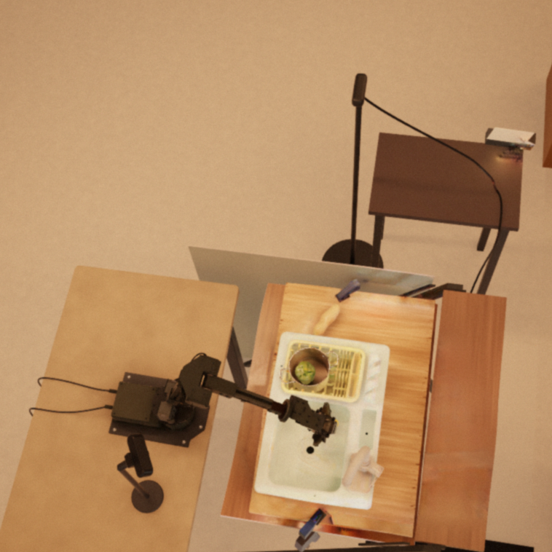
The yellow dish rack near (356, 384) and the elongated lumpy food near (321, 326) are 0.6 ft apart.
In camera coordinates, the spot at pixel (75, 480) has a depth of 6.9 ft.
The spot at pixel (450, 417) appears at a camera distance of 6.6 ft.
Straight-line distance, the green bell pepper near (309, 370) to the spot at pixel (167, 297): 1.5 ft.
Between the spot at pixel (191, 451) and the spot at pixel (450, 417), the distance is 2.0 ft.
